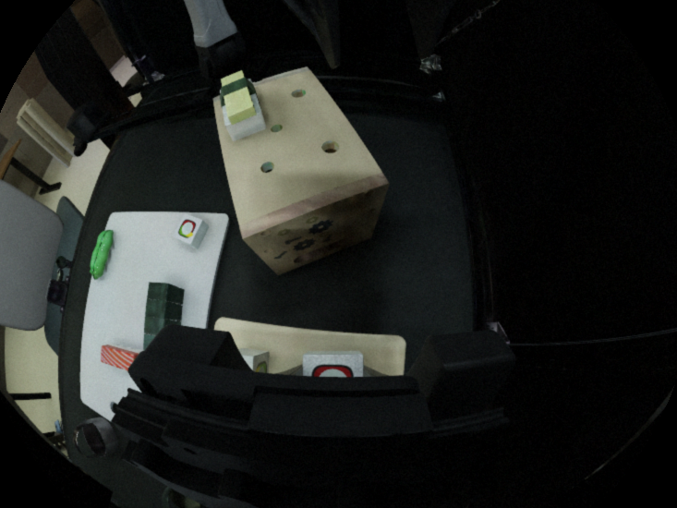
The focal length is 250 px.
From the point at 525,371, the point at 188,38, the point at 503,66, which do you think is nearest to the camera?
the point at 525,371

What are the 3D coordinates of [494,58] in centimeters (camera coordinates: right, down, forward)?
(22.0, -27.3, 22.7)

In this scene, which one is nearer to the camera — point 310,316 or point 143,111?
point 310,316

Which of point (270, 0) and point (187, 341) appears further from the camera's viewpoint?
point (270, 0)

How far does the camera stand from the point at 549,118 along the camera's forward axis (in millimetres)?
162

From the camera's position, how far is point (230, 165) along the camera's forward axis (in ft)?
0.674

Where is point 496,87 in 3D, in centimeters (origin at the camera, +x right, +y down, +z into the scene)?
(21.7, -22.8, 24.2)

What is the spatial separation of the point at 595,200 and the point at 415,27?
0.193m

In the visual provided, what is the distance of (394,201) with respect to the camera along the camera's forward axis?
1.106ft

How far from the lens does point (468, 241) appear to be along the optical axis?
32.2 centimetres

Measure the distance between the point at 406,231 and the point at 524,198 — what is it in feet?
0.519

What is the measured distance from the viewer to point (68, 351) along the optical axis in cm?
25.1

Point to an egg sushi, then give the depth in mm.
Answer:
(241,118), 192 mm

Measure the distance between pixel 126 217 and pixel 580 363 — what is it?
23.65 inches

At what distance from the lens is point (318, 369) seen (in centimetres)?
13.7

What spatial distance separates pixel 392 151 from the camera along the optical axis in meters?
0.366

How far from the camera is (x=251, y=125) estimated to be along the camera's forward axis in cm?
20.6

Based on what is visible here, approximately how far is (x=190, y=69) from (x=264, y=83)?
0.446 meters
